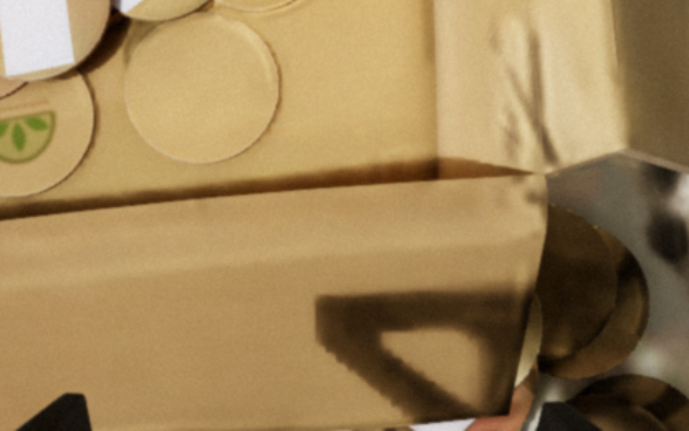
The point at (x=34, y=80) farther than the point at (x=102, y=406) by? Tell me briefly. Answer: Roughly 6.2 cm.
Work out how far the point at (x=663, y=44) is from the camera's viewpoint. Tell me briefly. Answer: Approximately 15.3 cm.
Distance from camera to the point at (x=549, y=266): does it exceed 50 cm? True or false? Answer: false
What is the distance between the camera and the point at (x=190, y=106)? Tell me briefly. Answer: 24.2 cm.
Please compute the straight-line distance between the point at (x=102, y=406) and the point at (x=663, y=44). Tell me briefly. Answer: Somewhere around 15.7 cm.
